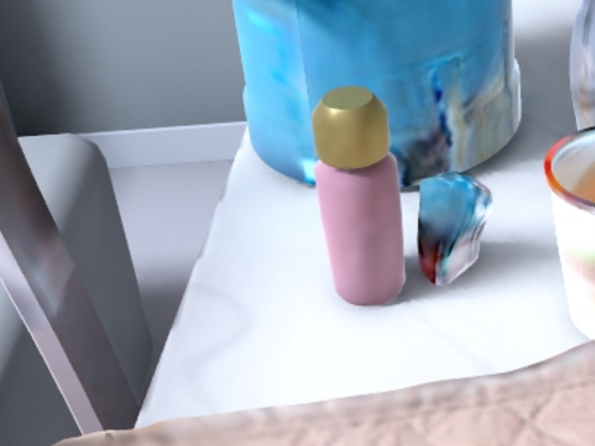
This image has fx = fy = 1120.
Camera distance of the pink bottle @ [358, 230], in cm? 51.4 cm.
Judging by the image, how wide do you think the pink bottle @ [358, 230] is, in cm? 3.6 cm.
